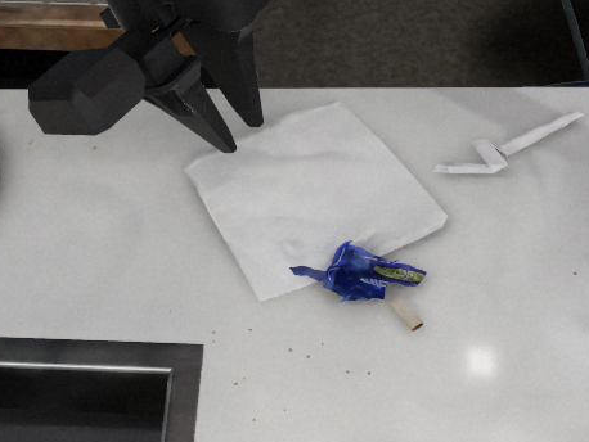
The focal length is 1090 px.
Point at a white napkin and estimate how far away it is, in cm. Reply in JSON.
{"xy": [280, 221], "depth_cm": 66.0}
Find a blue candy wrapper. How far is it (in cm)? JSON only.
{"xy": [351, 275], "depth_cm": 61.4}
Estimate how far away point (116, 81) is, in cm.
54.2
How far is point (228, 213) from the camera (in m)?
0.666
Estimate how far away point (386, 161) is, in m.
0.682
